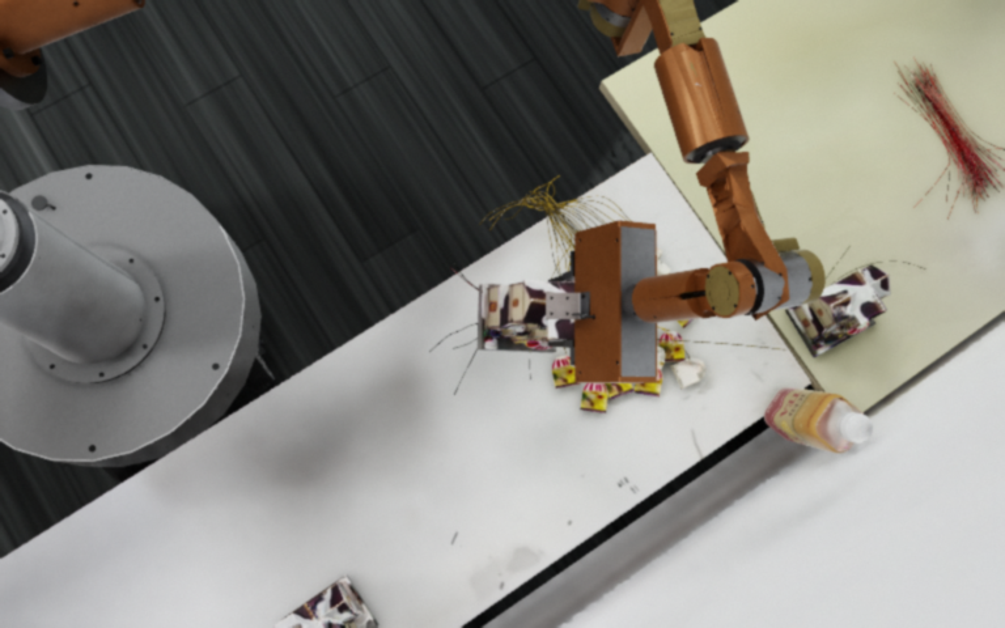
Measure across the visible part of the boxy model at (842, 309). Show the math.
True size: about 13.7 cm
Opposite edges: (799, 333), (889, 284)
Size in the image = sqrt((889 - 799)^2 + (333 - 284)^2) = 102 px
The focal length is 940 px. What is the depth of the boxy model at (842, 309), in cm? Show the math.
Depth = focal length * true size / size in the image = 940 * 13.7 / 102 = 126.3 cm
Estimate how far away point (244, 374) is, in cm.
177.7
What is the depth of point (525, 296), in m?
1.010
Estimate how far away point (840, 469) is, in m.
1.088
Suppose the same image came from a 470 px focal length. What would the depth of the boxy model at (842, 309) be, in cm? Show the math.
Depth = focal length * true size / size in the image = 470 * 13.7 / 102 = 63.1 cm
